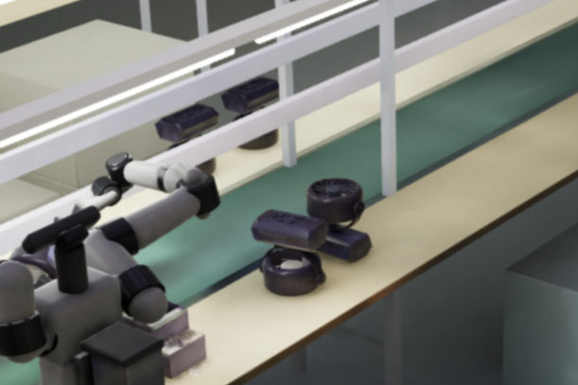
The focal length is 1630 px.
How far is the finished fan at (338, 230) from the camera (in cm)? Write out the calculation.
Actual span ≈ 24.3 cm
Opposite edges: (330, 178), (344, 261)
Span in the image = √((344 − 330)² + (261 − 178)²) = 84 px
Depth = focal length × actual span ÷ span in the image = 1630 × 24.3 ÷ 84 = 471.5 cm
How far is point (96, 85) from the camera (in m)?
3.603
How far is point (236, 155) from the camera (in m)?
5.217
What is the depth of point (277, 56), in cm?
486.1
